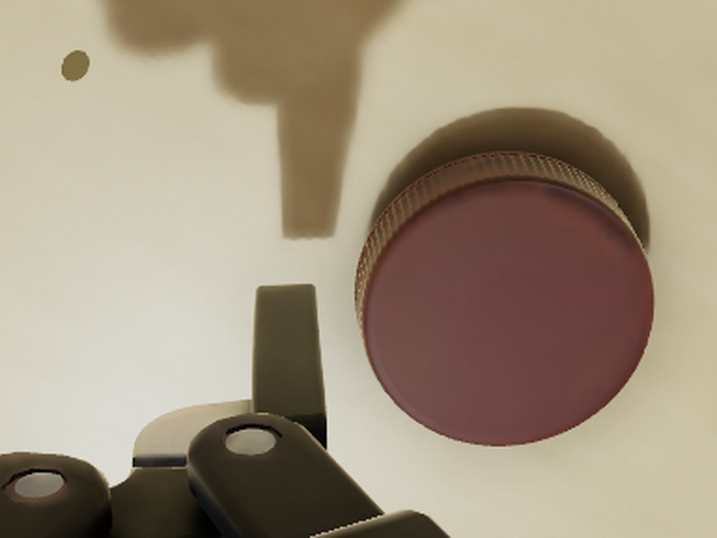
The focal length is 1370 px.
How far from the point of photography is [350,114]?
0.605ft

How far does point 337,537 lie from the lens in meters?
0.102

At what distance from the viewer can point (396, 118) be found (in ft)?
0.607

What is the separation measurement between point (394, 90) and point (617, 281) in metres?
0.039

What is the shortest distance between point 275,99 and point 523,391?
0.172 feet

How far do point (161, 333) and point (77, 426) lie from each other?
0.065 feet

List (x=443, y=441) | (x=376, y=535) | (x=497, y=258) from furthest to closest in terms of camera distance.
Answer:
(x=443, y=441) > (x=497, y=258) > (x=376, y=535)

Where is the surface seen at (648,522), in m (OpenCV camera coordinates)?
(0.045, 0.039, 0.212)

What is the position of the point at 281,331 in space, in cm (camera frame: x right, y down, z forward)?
(-0.9, 0.7, 15.1)

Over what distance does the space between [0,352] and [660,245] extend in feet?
0.312

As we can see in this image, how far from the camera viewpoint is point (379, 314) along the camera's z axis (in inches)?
7.22

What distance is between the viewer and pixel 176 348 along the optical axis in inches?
7.71

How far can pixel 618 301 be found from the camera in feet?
0.606

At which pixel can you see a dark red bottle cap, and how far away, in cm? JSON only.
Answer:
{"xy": [548, 299], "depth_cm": 18.4}

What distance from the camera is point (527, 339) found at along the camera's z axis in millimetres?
186

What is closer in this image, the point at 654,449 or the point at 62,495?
the point at 62,495

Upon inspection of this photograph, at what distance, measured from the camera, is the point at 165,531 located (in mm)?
119

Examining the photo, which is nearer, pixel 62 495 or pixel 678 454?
pixel 62 495
